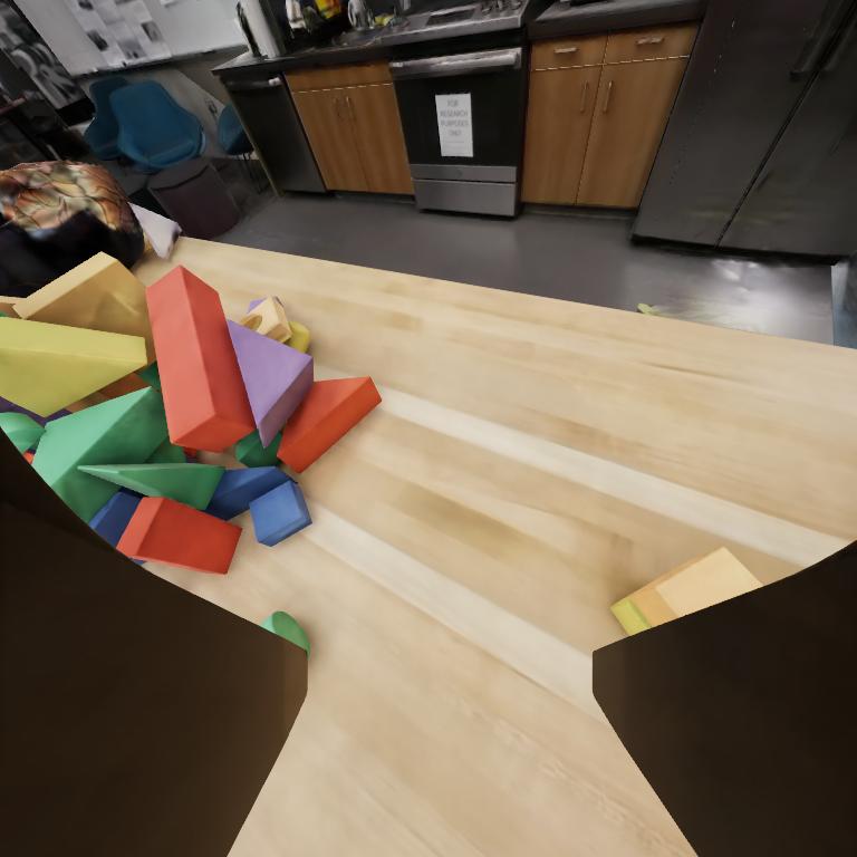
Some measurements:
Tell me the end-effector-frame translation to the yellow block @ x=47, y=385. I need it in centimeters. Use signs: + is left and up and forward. (25.8, 9.1, 13.0)
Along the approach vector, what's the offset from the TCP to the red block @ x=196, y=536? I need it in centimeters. 15.2
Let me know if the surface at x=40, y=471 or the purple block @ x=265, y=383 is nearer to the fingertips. purple block @ x=265, y=383
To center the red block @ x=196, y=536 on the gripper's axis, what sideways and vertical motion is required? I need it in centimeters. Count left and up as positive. (17.5, -1.6)
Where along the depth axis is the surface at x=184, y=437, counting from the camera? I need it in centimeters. 21.4
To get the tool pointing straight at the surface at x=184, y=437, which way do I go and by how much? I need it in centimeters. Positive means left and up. (16.6, 5.7)
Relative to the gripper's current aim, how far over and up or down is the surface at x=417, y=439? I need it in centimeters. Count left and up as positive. (1.5, 5.3)
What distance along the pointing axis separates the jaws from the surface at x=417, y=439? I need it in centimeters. 21.1
